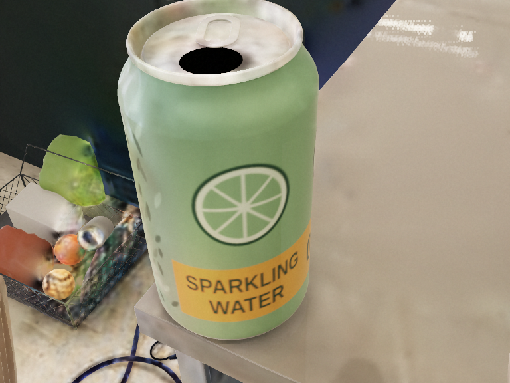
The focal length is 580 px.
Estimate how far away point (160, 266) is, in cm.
21.9
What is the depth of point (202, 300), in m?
0.216
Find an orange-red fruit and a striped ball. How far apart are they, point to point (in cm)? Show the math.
Orange-red fruit: pixel (66, 251), depth ≈ 140.1 cm
Striped ball: pixel (54, 286), depth ≈ 132.3 cm
Difference in the image plane ≈ 7.2 cm
Depth difference = 140.1 − 132.3 = 7.8 cm
Distance = √(difference in the image plane² + depth difference²) = √(7.2² + 7.8²) = 10.6 cm
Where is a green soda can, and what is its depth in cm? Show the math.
Pixel: (249, 190)
Edge pixels: (132, 170), (314, 170)
Size in the image = 314 − 132 = 182 px
Real size ≈ 6.1 cm
Distance = focal length × real size / size in the image = 580 × 6.1 / 182 = 19.4 cm
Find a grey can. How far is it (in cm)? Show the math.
Pixel: (103, 227)
Edge pixels: (86, 224), (104, 242)
Size in the image = √((104 − 86)² + (242 − 224)²) = 25 px
Real size ≈ 6.2 cm
Distance = focal length × real size / size in the image = 580 × 6.2 / 25 = 143.8 cm
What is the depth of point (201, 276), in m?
0.207
